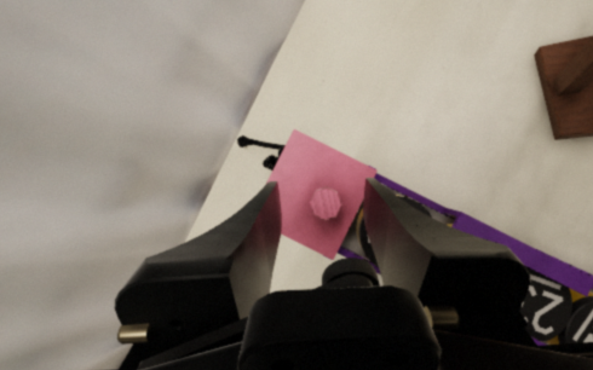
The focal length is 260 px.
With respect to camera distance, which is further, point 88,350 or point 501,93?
point 88,350

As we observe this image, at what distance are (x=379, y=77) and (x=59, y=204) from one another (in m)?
0.34

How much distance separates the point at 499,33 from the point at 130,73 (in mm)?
370

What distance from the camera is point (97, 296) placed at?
327 mm

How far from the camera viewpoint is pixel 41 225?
0.26 meters

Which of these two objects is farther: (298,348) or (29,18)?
(29,18)

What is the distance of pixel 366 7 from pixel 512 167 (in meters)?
0.26

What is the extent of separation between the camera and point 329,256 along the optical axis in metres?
0.16

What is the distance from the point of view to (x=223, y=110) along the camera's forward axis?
1.149 ft

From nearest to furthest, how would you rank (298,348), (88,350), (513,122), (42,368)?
(298,348) → (513,122) → (42,368) → (88,350)

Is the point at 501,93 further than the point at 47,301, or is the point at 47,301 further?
the point at 47,301

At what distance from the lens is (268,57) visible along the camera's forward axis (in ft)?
1.18

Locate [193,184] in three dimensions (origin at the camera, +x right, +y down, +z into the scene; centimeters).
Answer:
(-13.3, -0.5, 36.5)

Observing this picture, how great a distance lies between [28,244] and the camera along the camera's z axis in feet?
0.83

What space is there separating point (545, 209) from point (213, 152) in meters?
0.37

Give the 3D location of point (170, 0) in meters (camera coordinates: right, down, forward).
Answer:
(-0.117, -0.177, 0.246)

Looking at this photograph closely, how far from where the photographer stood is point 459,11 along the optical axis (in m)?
0.25

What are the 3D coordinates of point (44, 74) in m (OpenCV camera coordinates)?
(-0.184, -0.085, 0.209)

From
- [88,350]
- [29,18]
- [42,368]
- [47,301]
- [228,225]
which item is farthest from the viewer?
[88,350]

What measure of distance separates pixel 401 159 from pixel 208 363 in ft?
0.87

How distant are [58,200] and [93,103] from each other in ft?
0.30

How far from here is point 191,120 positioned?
31.8 cm

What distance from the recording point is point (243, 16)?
0.30 m
